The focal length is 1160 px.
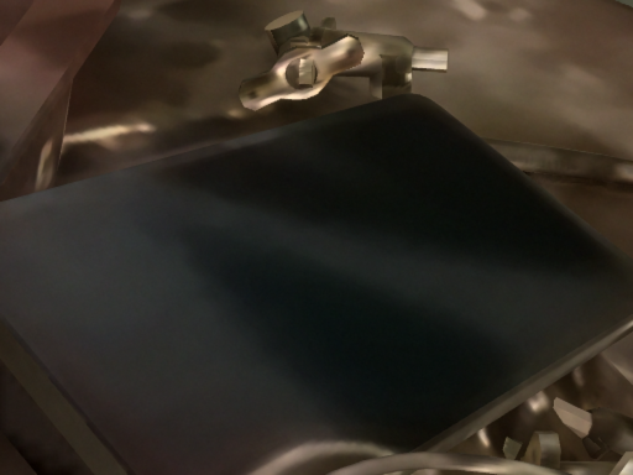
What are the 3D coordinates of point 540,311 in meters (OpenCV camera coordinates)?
(0.049, 0.016, 0.252)

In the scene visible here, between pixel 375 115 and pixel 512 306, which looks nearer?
pixel 512 306

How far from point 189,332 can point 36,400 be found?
30 mm

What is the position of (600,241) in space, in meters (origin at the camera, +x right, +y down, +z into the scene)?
(0.069, 0.001, 0.283)

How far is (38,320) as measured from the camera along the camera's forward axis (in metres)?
0.201

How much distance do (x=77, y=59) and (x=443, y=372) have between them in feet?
0.374

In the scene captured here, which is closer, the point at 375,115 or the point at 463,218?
the point at 463,218

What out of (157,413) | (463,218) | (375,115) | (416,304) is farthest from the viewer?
(375,115)

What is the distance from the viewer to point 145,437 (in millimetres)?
189

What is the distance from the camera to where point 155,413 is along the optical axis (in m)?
0.193

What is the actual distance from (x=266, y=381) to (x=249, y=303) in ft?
0.067

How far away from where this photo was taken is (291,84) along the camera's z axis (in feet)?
1.108

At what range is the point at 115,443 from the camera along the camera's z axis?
18.6 centimetres

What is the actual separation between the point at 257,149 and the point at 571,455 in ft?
0.325

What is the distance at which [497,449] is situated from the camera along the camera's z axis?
9.60 inches

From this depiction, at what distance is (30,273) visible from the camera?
0.688 ft

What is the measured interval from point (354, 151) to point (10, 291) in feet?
0.334

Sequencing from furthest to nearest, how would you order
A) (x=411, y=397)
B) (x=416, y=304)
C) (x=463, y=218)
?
(x=463, y=218)
(x=416, y=304)
(x=411, y=397)

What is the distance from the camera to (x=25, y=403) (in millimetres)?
240

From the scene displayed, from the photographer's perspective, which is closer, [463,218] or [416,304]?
[416,304]

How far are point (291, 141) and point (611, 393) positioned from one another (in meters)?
0.098

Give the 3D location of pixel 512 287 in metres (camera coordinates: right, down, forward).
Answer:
(0.043, 0.011, 0.256)

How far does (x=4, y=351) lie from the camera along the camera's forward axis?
0.664 feet
